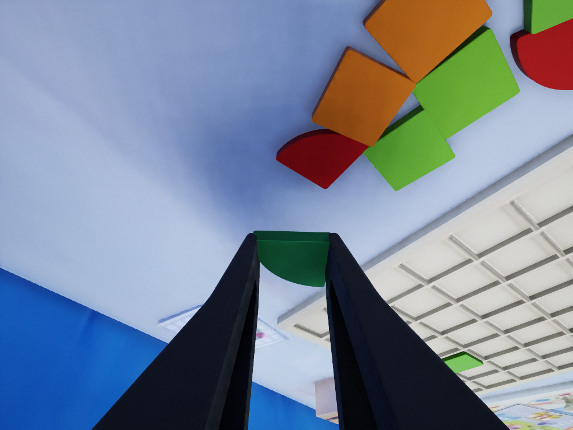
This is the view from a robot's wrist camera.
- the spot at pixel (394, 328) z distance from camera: 63 mm
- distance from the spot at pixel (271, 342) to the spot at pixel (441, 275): 134 mm
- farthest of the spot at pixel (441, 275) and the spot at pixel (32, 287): the spot at pixel (32, 287)
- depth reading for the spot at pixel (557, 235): 151 mm
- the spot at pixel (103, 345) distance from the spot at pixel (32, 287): 60 mm
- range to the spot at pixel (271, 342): 239 mm
